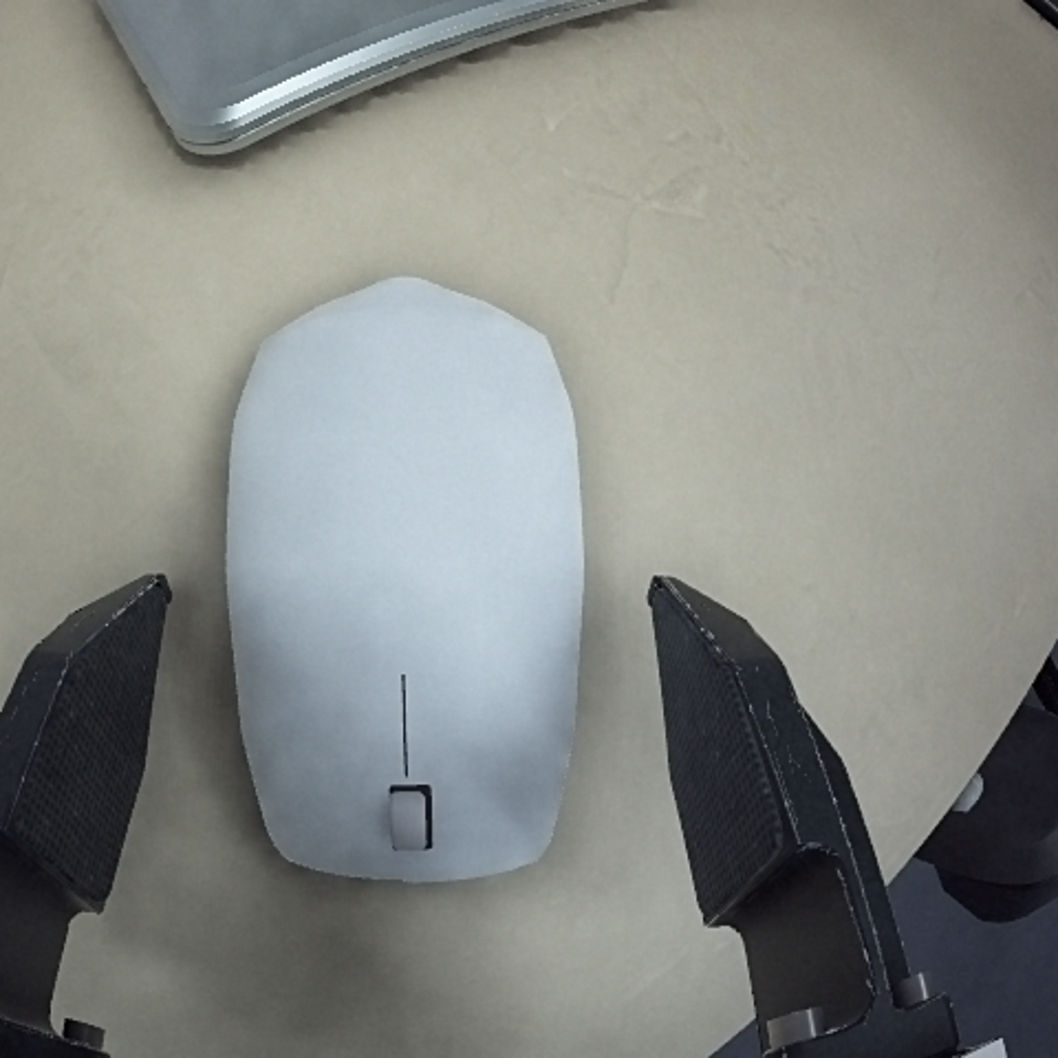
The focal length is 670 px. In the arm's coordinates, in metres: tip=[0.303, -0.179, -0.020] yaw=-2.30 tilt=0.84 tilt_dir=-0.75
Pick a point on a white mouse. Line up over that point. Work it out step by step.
White mouse: pixel (433, 481)
Where the gripper would land: (406, 590)
Gap right in the picture ≈ 0.004 m
Gap up in the picture ≈ 0.016 m
Picture right, in the arm's axes = (cos(yaw), sin(yaw)) = (cos(-2.30), sin(-2.30)) = (-0.666, -0.746)
Picture up, in the arm's axes = (-sin(yaw), cos(yaw)) = (0.746, -0.666)
Move = gap right × picture right + gap up × picture up = 0.004 × (-0.666, -0.746) + 0.016 × (0.746, -0.666) = (0.009, -0.014) m
Target = tip + move = (0.303, -0.179) + (0.009, -0.014) = (0.312, -0.193) m
Length of the move = √(0.009² + (-0.014)²) = 0.017 m
Lined up to begin with (within 0.02 m)? 0.017 < 0.02, so yes
